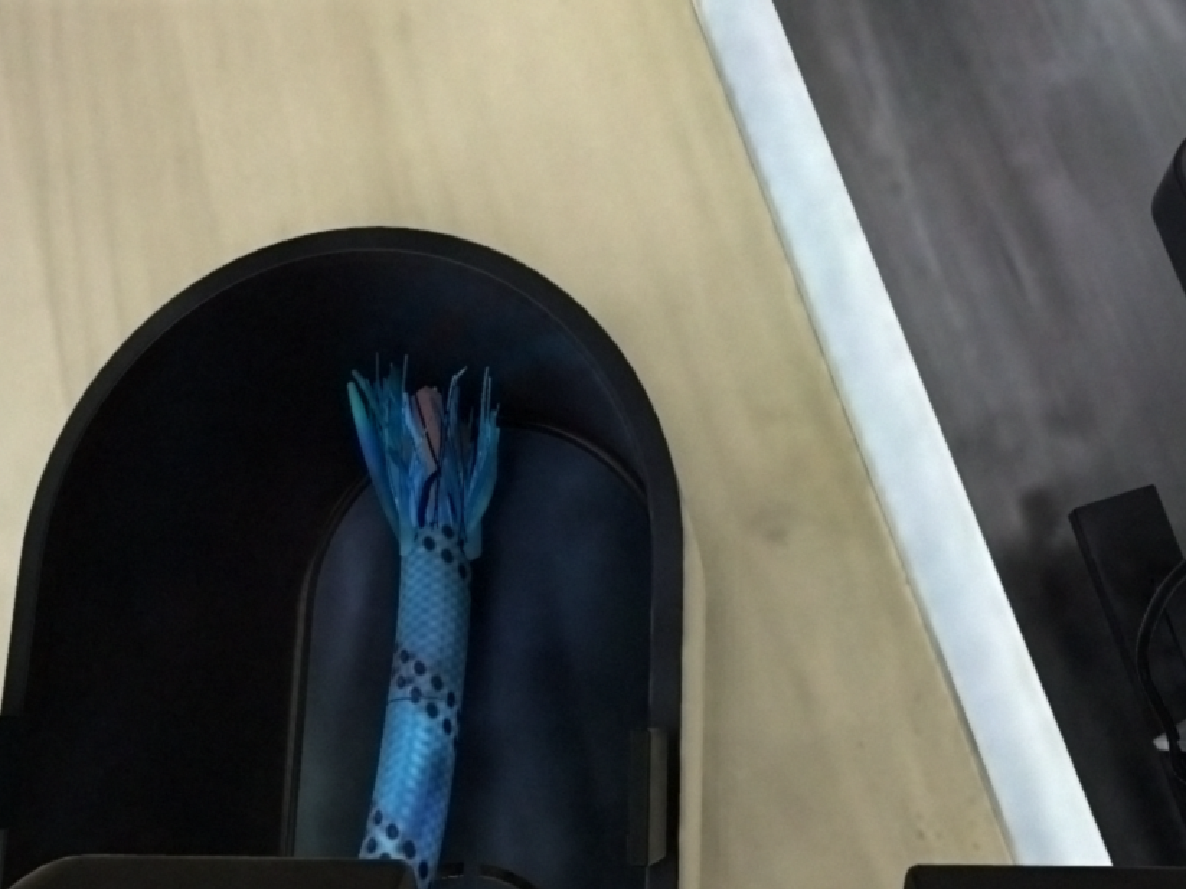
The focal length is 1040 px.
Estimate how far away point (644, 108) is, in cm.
20.8
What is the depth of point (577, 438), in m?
0.19
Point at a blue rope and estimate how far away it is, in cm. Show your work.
Position in the image: (435, 536)
Edges: (423, 387), (435, 870)
Size in the image = √((435 - 423)² + (870 - 387)²) = 483 px
Actual size ≈ 7.9 cm
Distance from the camera = focal length × actual size / size in the image = 1040 × 7.9 / 483 = 17.0 cm
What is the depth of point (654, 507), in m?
0.13
